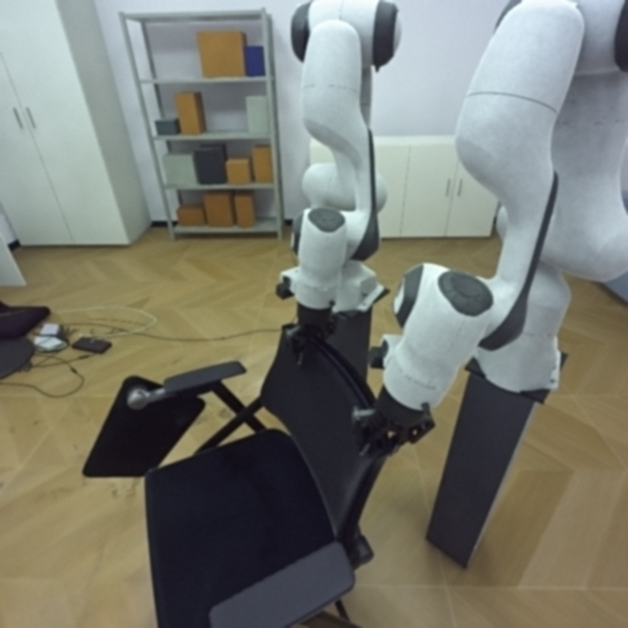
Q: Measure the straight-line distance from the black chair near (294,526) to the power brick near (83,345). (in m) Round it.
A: Around 1.87 m.
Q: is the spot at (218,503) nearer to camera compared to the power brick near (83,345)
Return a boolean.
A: true
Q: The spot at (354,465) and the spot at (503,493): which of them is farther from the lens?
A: The spot at (503,493) is further.
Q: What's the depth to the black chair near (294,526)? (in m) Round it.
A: It's about 0.84 m away.
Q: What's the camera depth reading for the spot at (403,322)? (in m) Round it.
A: The camera is 0.52 m from the spot at (403,322).
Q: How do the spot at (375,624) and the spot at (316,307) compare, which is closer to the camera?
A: That's the spot at (316,307).
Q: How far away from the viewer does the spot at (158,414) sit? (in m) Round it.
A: 1.02 m or so.
